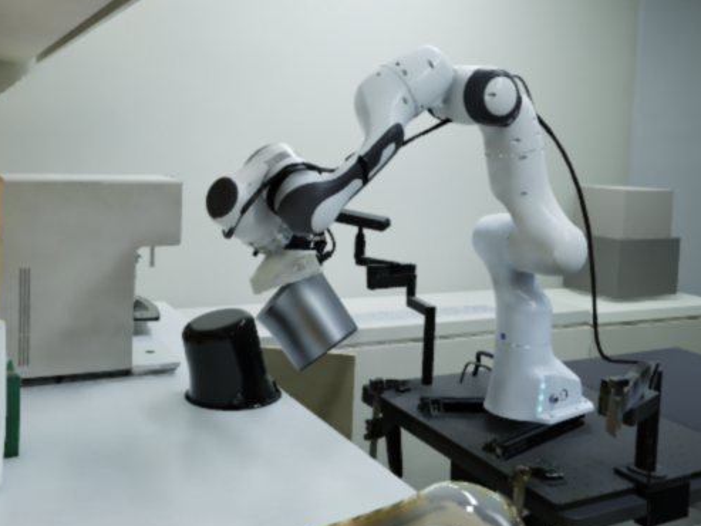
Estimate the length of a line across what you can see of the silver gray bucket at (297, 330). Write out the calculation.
Real span ≈ 14.6 cm
Edge pixels: (275, 340), (337, 295)
Apparent span = √((337 − 275)² + (340 − 295)²) = 77 px
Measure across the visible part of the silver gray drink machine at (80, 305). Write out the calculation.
Real span ≈ 38.8 cm
Edge pixels: (80, 380), (82, 174)
Apparent span = √((82 − 80)² + (380 − 174)²) = 206 px
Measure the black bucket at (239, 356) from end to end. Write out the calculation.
Real span ≈ 18.1 cm
Edge pixels: (228, 308), (233, 410)
Apparent span = √((233 − 228)² + (410 − 308)²) = 102 px
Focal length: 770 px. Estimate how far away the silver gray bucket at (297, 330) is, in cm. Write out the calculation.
Depth = focal length × real span ÷ apparent span = 770 × 14.6 ÷ 77 = 146.0 cm
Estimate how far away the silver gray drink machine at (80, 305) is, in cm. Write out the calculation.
Depth = focal length × real span ÷ apparent span = 770 × 38.8 ÷ 206 = 145.0 cm
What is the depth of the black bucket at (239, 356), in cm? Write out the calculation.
Depth = focal length × real span ÷ apparent span = 770 × 18.1 ÷ 102 = 136.6 cm
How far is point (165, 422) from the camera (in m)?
1.252
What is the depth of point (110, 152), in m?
2.536
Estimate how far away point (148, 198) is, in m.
1.464
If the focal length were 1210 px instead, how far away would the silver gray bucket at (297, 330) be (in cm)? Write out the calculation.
Depth = focal length × real span ÷ apparent span = 1210 × 14.6 ÷ 77 = 229.4 cm
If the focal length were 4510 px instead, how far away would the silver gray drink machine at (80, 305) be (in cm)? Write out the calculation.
Depth = focal length × real span ÷ apparent span = 4510 × 38.8 ÷ 206 = 849.5 cm
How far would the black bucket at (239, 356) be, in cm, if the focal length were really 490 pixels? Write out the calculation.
Depth = focal length × real span ÷ apparent span = 490 × 18.1 ÷ 102 = 87.0 cm
